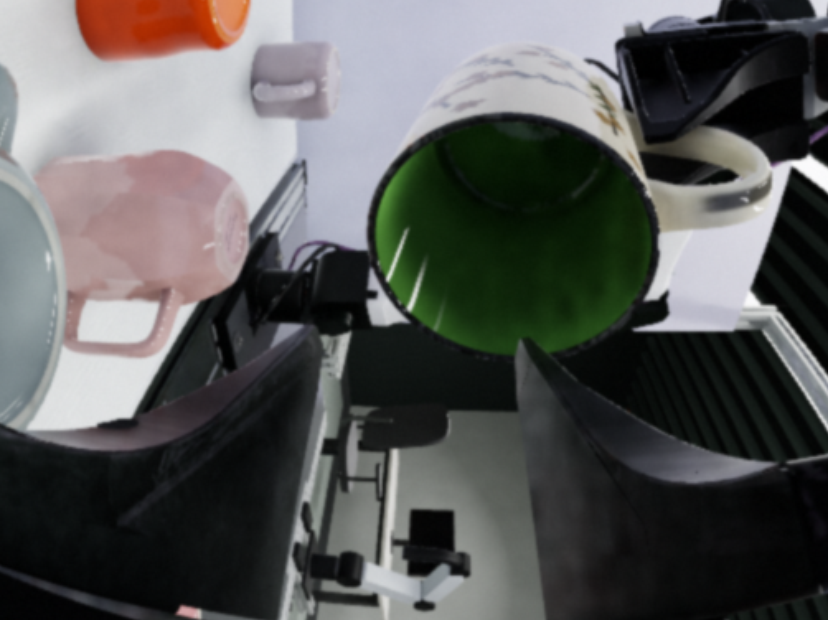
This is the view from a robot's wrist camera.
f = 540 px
By how much should the gripper move forward to bring its tips level with the cream mug at (508, 254)? No need to be exact. Reply in plain English. Answer: Roughly 9 centimetres ahead of the tips.
can u tell if the cream mug at (508, 254) is left or right of gripper
Reply in plain English. Answer: I'm going with right.
How much approach distance remains between the fingertips and the dusty pink mug at (198, 234)? No need to be exact. Reply in plain English. Answer: I'd say 8 centimetres.
